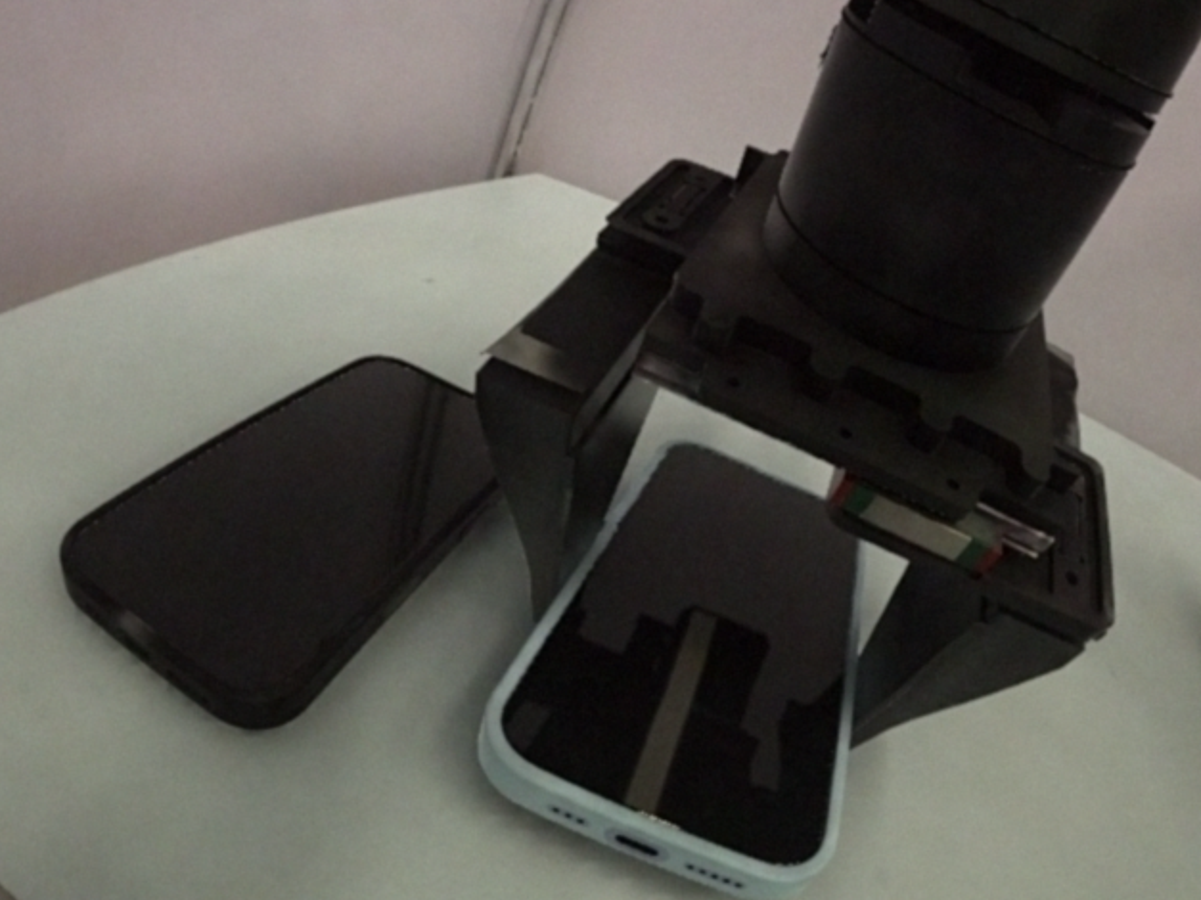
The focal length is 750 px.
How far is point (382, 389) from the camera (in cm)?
23.6
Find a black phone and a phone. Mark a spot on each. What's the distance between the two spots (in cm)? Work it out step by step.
Black phone: pixel (389, 491), depth ≈ 19.6 cm
Phone: pixel (696, 607), depth ≈ 18.5 cm
Offset across the image ≈ 9.0 cm
Depth offset = 19.6 − 18.5 = 1.1 cm
Distance = √(offset across the image² + depth offset²) = √(9.0² + 1.1²) = 9.1 cm
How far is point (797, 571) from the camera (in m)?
0.214
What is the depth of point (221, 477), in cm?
17.1
